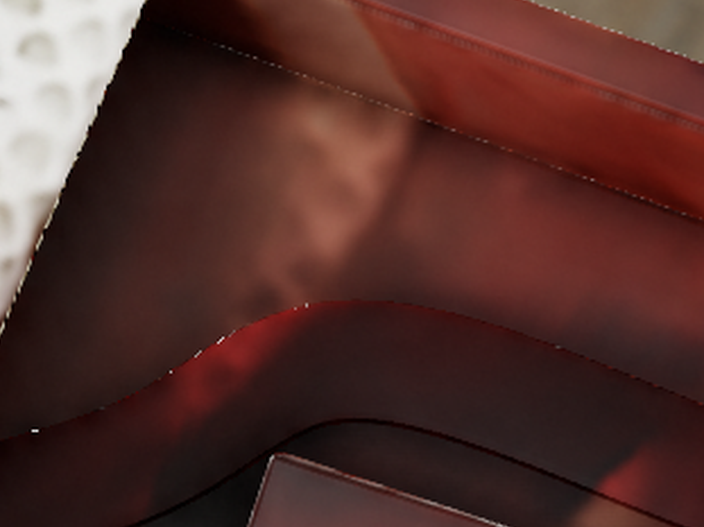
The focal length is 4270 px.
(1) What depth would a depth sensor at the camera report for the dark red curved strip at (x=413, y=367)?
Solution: Roughly 56.9 cm
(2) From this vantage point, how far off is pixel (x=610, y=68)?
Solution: Roughly 53.8 cm
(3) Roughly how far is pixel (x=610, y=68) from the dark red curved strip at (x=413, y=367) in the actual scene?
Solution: Roughly 5.5 cm
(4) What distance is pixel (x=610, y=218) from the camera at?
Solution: Roughly 57.7 cm
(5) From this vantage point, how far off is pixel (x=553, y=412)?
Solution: Roughly 56.7 cm
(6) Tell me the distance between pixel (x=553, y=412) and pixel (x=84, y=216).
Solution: Roughly 7.0 cm
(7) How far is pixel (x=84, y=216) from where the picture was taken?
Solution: Roughly 58.0 cm
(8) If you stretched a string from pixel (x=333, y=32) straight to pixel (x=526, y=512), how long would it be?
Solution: Roughly 6.9 cm
